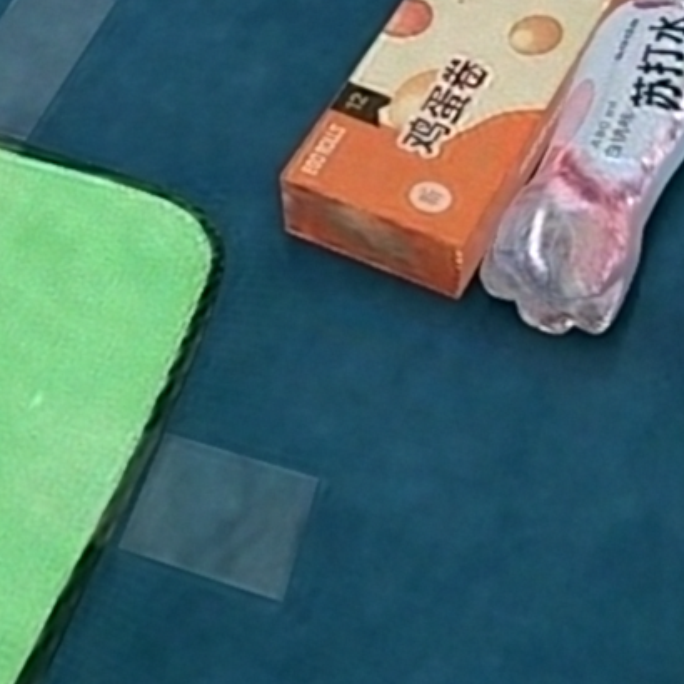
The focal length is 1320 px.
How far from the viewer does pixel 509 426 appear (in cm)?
55.8

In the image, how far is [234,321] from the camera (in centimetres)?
58.5

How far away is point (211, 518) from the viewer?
54.3 cm

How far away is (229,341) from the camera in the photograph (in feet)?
1.904

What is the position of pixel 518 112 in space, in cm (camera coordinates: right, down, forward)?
(7.9, -10.2, 58.2)

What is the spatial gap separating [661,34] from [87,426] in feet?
0.991

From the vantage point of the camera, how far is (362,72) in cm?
59.5

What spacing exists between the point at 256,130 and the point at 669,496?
25.5cm

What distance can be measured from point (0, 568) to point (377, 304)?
19.0cm

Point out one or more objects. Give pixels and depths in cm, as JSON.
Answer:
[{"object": "clear drink bottle", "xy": [631, 55], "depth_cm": 57.2}, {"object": "orange snack box", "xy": [487, 22], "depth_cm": 60.8}]

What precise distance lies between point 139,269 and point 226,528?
127 mm

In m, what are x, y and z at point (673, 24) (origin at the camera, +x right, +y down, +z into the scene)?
(0.149, -0.142, 0.579)

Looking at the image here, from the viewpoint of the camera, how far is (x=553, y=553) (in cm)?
53.2

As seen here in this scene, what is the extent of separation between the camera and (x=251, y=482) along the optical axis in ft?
1.801

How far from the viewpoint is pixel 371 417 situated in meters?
0.561
